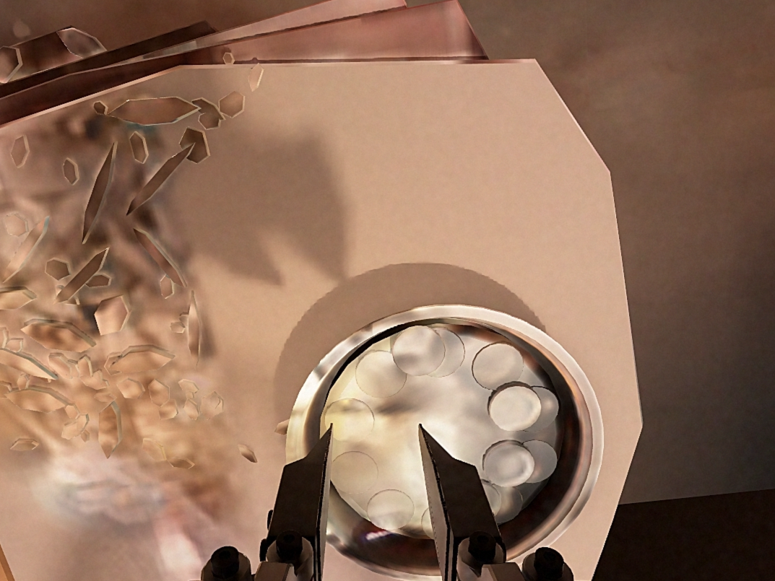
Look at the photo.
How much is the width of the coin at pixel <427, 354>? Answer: The breadth of the coin at pixel <427, 354> is about 1.0 in.
